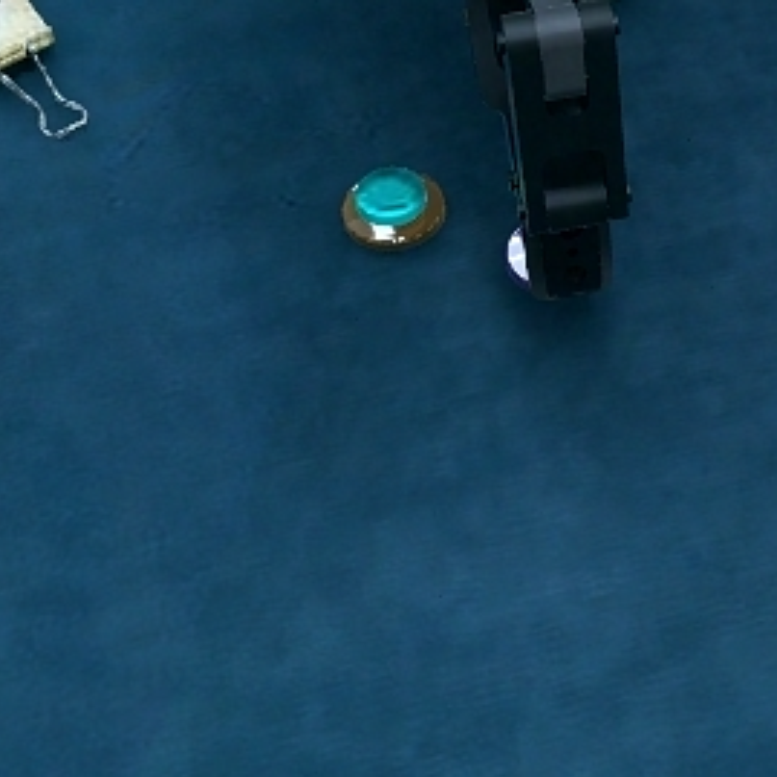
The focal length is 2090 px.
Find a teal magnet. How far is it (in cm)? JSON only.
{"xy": [382, 203], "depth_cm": 60.3}
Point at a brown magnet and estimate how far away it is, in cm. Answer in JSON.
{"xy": [353, 226], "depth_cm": 60.7}
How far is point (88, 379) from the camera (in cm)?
58.5
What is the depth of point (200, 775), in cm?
50.5
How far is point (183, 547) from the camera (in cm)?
54.7
